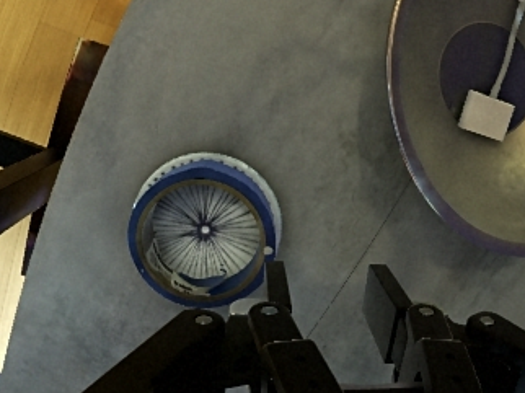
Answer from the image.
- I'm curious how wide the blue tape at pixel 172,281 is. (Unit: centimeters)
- Approx. 9.3 centimeters
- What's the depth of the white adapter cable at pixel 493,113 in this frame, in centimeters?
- Approx. 24.6 centimeters
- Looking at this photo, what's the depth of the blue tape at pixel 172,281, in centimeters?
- Approx. 28.5 centimeters
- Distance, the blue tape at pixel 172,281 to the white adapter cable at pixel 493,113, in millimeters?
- Approx. 243 millimeters
